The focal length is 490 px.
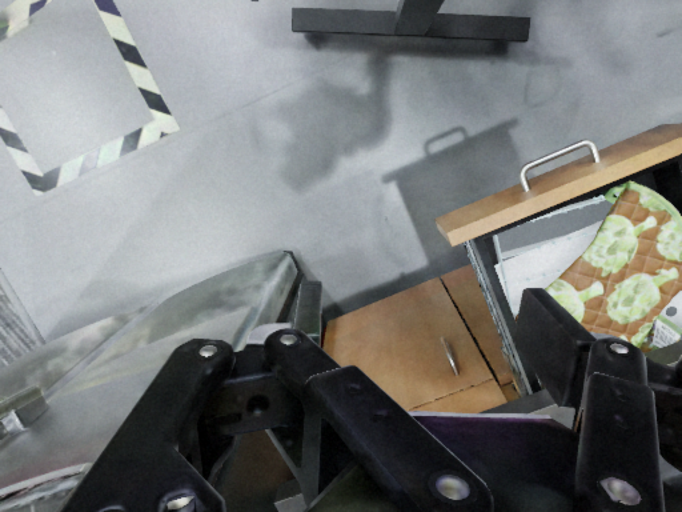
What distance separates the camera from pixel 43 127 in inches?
55.49

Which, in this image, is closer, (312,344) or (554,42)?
(312,344)

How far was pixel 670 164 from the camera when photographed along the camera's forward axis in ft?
2.053

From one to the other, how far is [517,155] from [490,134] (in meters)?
0.097

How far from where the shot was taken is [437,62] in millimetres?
1324

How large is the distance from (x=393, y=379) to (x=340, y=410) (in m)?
0.870

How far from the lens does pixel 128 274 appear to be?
4.927 feet

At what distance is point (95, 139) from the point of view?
1.411 metres

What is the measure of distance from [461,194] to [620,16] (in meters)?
0.604

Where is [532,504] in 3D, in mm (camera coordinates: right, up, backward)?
(31, -40, -78)

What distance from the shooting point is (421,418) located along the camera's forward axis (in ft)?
0.324

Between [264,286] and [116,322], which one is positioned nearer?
[264,286]

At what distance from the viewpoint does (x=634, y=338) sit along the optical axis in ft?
2.194

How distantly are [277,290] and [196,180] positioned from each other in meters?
0.508

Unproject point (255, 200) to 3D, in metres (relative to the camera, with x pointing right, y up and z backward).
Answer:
(-0.252, 0.162, -1.433)

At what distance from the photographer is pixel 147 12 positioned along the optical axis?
1.326 meters

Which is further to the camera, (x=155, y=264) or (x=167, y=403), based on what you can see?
(x=155, y=264)

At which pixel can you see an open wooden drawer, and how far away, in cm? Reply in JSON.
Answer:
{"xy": [661, 148], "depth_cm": 58.4}
